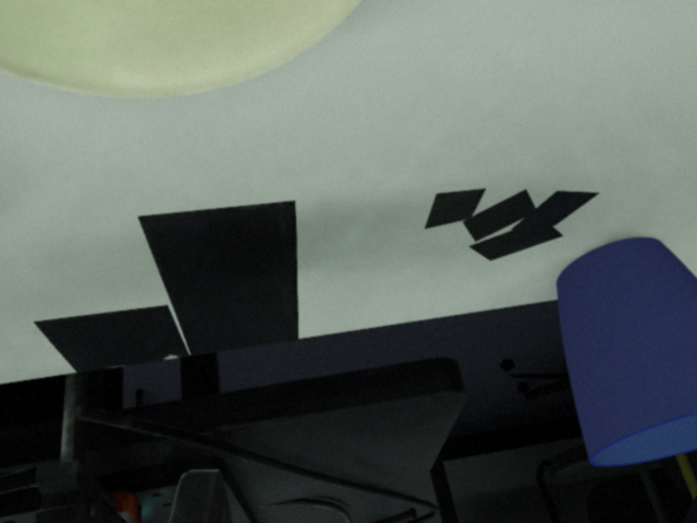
- lens-to-blue cup near x=645, y=393 distance: 23 cm
- pixel x=203, y=245 depth value: 22 cm
- distance from camera to pixel x=601, y=244: 27 cm
- pixel x=420, y=224 depth: 23 cm
- pixel x=207, y=192 z-depth: 20 cm
- viewer distance to pixel x=223, y=301: 25 cm
- pixel x=83, y=411 distance from viewpoint: 25 cm
